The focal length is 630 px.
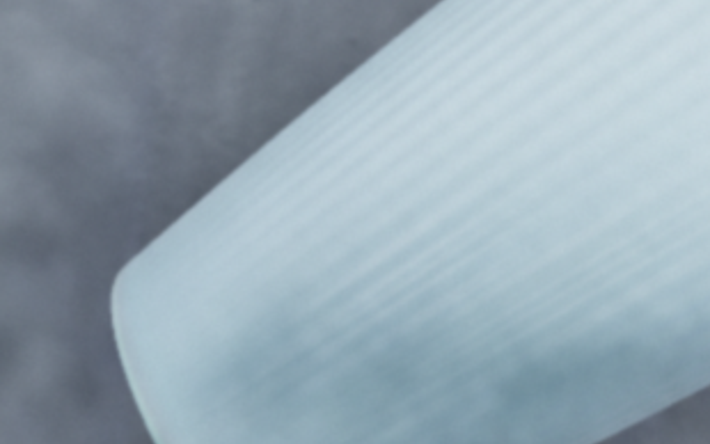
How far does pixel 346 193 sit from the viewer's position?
3.22 inches

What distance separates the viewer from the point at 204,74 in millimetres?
149

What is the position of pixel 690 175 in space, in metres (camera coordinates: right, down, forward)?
(0.038, -0.006, 0.076)

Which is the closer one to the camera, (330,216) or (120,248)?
(330,216)

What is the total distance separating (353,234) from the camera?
80 mm

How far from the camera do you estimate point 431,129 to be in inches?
3.20

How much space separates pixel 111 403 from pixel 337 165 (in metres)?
0.082

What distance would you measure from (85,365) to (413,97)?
0.309 feet

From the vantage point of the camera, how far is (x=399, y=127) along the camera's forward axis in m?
0.083

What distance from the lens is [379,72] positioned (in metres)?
0.093

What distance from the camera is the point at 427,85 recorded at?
0.278ft

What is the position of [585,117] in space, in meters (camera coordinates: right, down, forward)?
(0.027, -0.013, 0.077)

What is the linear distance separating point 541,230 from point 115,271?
97 millimetres

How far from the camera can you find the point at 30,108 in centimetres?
14.3

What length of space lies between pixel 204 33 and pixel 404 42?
7.4 cm

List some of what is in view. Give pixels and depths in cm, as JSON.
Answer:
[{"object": "blue cup", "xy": [518, 252], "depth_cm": 7.7}]
